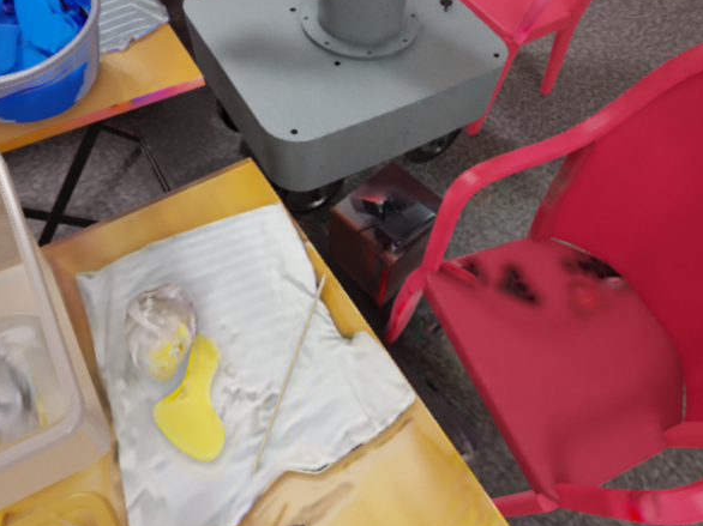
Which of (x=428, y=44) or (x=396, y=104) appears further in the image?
(x=428, y=44)

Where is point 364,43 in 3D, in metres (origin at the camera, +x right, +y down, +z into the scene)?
(0.025, -0.437, 0.959)

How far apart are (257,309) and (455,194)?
31.7cm

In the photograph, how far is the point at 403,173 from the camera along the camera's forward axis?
3.491ft

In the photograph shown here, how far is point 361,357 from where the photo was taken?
526mm

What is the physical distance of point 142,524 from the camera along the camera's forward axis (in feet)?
1.426

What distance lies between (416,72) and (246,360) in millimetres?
691

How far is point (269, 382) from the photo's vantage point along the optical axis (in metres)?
0.507

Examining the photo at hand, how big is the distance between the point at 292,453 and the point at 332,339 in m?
0.126

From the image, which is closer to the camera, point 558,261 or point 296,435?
point 296,435

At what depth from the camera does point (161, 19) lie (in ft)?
2.312

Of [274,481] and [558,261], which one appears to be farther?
[558,261]

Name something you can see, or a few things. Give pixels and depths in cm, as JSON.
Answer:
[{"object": "translucent plastic bowl", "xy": [70, 54], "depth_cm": 52.9}, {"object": "plastic bag", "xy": [170, 318], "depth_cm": 50.2}, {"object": "red armchair", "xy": [572, 364], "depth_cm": 72.9}, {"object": "white cloth", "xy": [233, 264], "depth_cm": 57.4}]

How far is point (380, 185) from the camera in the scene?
1.041 meters

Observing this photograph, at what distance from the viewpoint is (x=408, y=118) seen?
0.936 meters

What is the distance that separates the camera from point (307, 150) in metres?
0.863

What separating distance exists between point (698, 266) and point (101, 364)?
0.811m

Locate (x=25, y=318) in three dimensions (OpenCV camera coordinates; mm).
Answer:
(-343, 58, 508)
